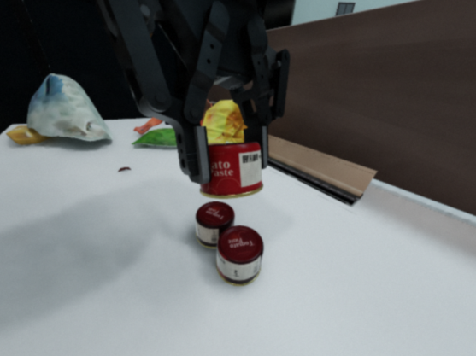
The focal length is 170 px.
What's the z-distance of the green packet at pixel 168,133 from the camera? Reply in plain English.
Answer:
The green packet at pixel 168,133 sits about 496 mm away.
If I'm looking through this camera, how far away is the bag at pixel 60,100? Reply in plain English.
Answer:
It's about 441 mm away.
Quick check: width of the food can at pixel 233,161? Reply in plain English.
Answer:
I'd put it at 38 mm.
